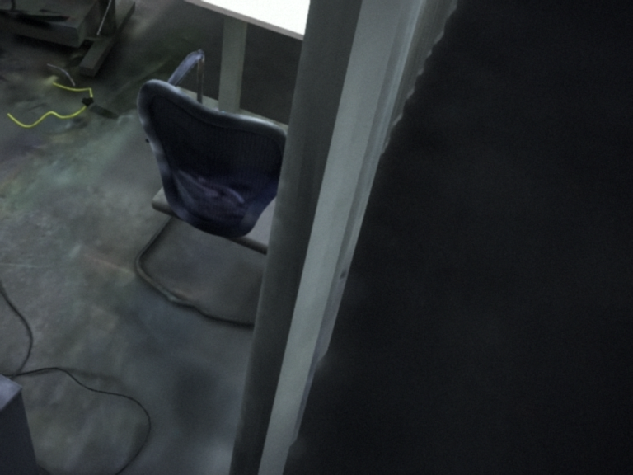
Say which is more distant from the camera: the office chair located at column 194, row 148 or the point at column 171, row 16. The point at column 171, row 16.
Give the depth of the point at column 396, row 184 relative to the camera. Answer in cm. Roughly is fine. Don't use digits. Three hundred seventy centimetres.
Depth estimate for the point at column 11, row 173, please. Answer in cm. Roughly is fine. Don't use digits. Three hundred forty-one centimetres.
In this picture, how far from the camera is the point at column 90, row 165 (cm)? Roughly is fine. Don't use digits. Three hundred fifty-one centimetres.
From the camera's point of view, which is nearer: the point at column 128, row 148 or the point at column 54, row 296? The point at column 54, row 296.
